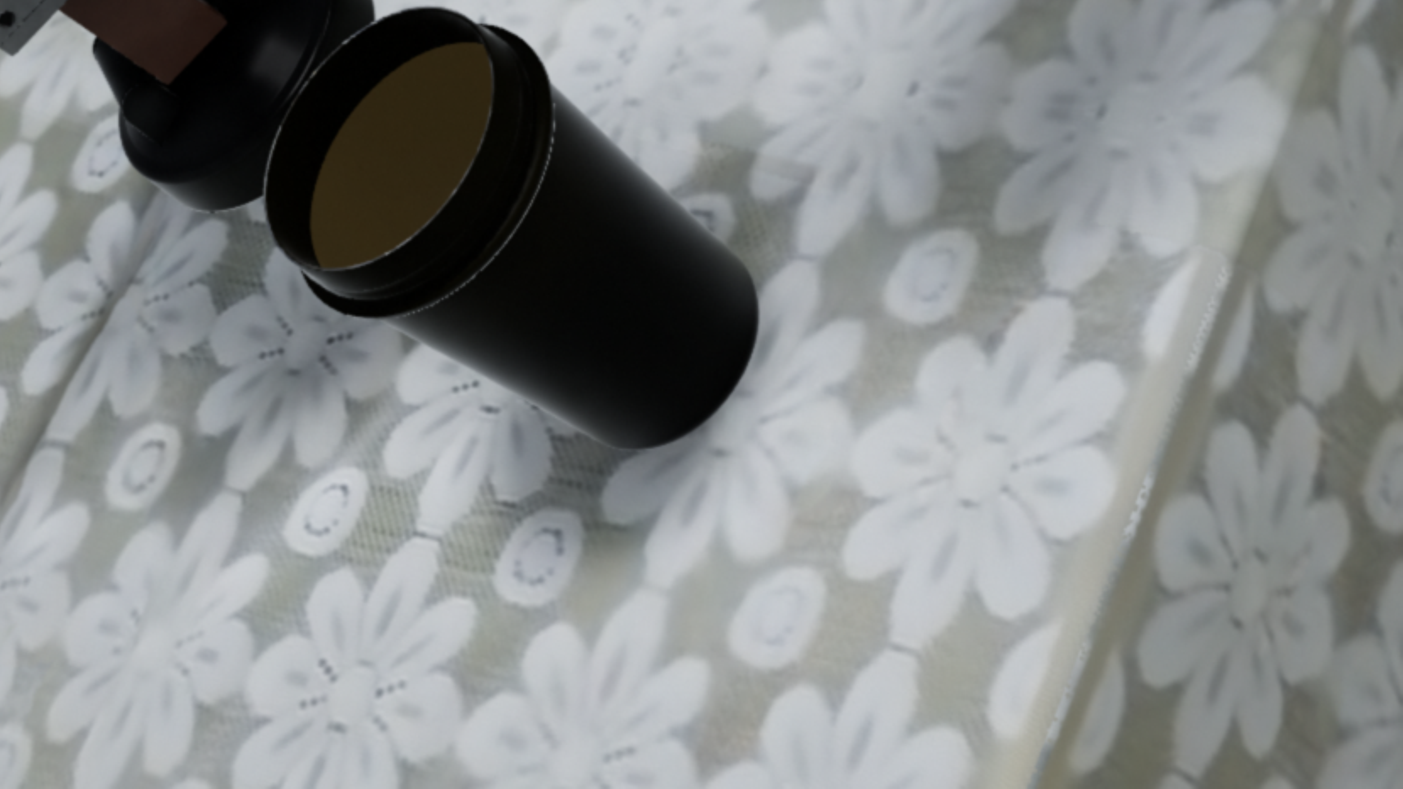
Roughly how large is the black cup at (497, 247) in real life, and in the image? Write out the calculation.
Physical size ≈ 14.9 cm
Opposite edges: (318, 66), (685, 436)
Size in the image = √((685 − 318)² + (436 − 66)²) = 521 px
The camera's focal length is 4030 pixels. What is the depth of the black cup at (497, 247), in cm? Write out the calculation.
Depth = focal length × physical size ÷ size in the image = 4030 × 14.9 ÷ 521 = 115.3 cm
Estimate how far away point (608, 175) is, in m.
1.10
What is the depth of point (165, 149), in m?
1.23
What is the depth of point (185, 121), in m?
1.22
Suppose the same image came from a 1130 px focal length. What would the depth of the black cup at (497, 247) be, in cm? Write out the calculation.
Depth = focal length × physical size ÷ size in the image = 1130 × 14.9 ÷ 521 = 32.3 cm
